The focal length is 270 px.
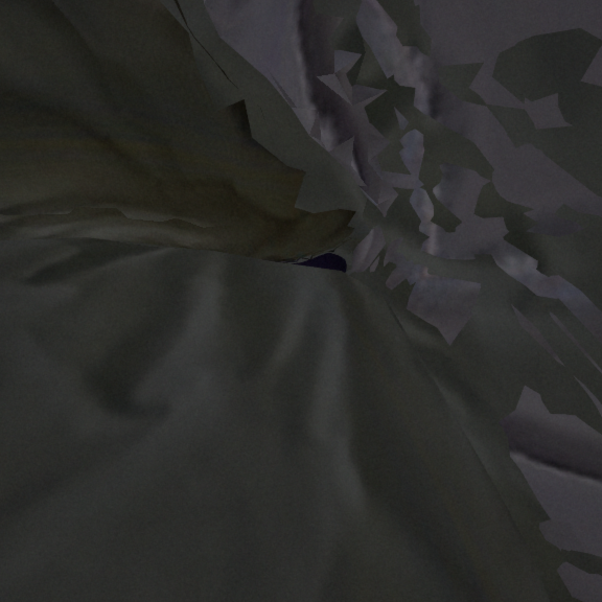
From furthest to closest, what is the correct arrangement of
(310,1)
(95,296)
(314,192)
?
1. (314,192)
2. (95,296)
3. (310,1)

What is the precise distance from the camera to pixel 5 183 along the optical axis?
0.368 feet

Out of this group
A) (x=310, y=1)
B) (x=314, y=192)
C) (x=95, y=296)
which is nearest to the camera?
(x=310, y=1)

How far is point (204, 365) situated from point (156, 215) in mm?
98

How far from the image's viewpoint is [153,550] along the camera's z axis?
8.0cm

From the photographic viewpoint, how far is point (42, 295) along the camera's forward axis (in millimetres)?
102

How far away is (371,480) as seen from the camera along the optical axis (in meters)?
0.097

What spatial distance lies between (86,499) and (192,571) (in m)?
0.035

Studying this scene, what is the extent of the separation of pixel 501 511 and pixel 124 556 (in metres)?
0.121

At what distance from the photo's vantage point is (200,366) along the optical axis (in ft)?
0.333

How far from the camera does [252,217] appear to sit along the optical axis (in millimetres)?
135

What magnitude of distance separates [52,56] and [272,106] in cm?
8.3

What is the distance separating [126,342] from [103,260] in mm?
41

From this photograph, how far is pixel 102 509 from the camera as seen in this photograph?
0.267 feet

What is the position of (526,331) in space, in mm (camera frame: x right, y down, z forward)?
(81, 9, 96)

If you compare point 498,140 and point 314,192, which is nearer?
point 498,140

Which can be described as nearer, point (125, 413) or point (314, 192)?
point (125, 413)

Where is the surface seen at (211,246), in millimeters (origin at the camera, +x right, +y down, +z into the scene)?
(-56, -38, 165)

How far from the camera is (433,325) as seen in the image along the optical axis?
137 mm

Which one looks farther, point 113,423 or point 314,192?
point 314,192

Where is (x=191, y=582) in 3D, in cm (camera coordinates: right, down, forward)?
(-2.8, 7.1, 7.9)

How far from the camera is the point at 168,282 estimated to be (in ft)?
0.375

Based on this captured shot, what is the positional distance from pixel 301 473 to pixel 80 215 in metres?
0.156
